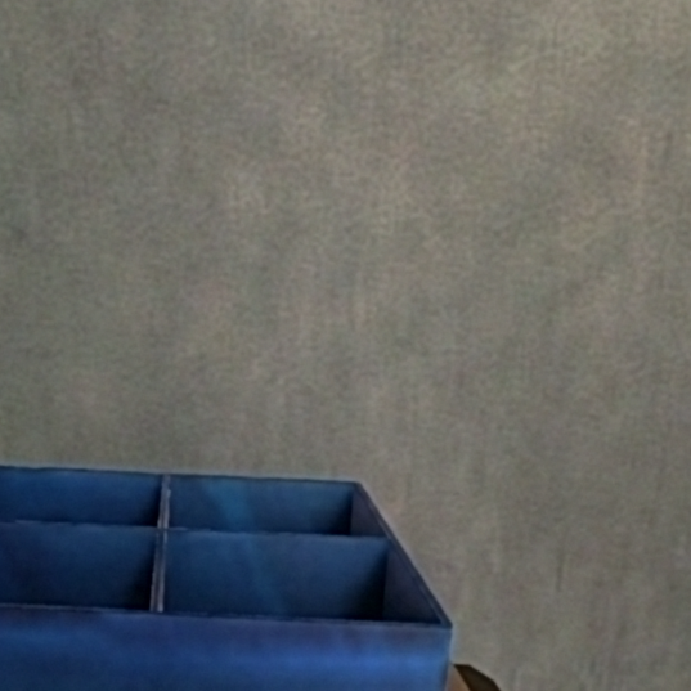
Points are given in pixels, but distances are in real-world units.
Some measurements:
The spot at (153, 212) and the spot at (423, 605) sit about 16 cm from each other.
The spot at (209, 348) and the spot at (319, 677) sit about 16 cm from each other.
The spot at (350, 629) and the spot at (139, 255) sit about 16 cm from each other.
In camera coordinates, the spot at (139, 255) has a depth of 26 cm.
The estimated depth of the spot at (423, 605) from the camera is 12 cm.
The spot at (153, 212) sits 26 cm from the camera.
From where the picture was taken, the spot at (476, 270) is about 27 cm away.
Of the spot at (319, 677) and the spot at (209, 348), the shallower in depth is the spot at (319, 677).
